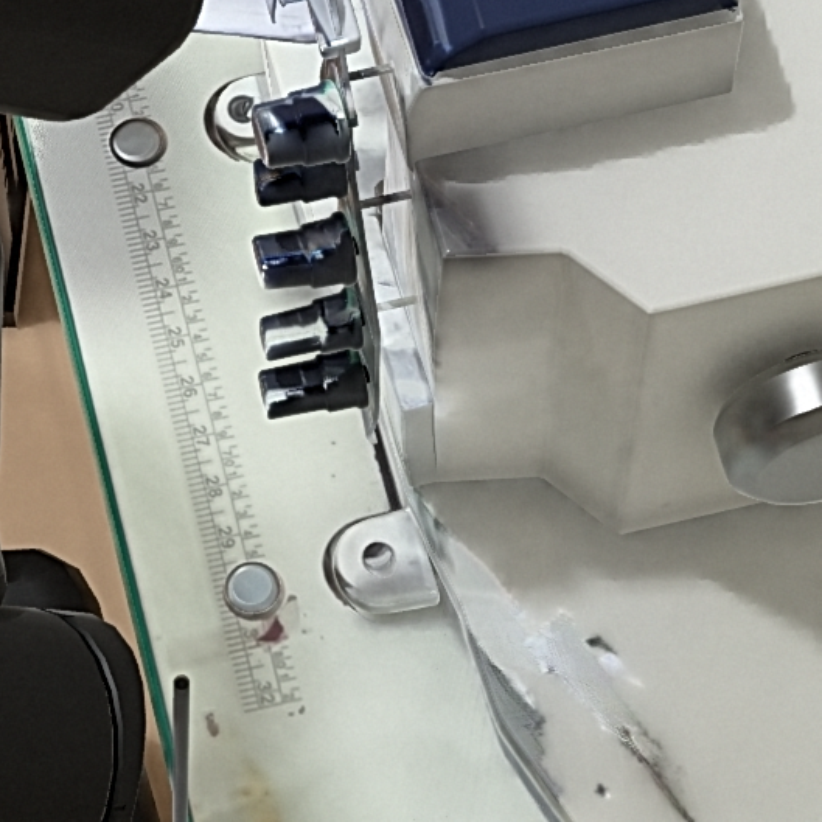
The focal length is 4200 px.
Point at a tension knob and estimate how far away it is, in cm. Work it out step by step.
Position in the image: (308, 386)
Endpoints: (259, 390), (369, 377)
Span in pixels = √((369 - 259)² + (390 - 377)²) = 111 px
Actual span ≈ 4.6 cm
Distance from the camera = focal length · actual span / span in pixels = 4200 · 4.6 / 111 = 174.1 cm
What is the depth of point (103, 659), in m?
1.213
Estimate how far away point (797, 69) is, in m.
1.694
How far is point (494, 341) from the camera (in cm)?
172.3
